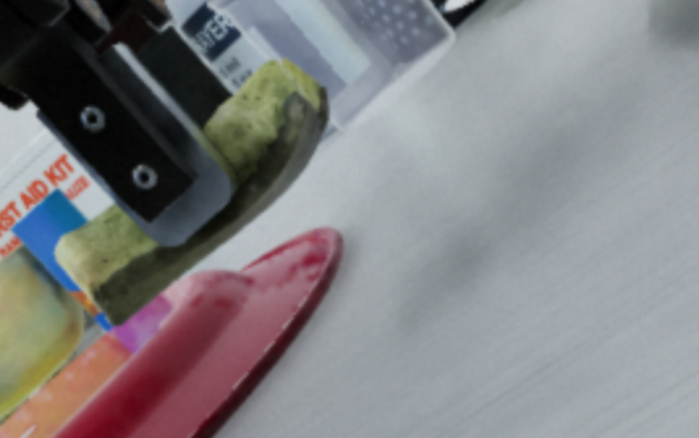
Compared with the yellow green sponge near x=113, y=245, the red round dish near x=77, y=428 is farther from the lens by 10.0 cm.
Compared with the surface at x=176, y=48, the yellow bowl near x=14, y=355 is farther from the lens by 48.8 cm.
Compared with the surface at x=524, y=284, the surface at x=697, y=32 is farther from the lens by 6.9 cm.
Compared with the surface at x=378, y=407, the surface at x=312, y=258 is farther from the lens by 17.5 cm.
The camera sees the surface at x=697, y=116 at a depth of 24.6 cm.
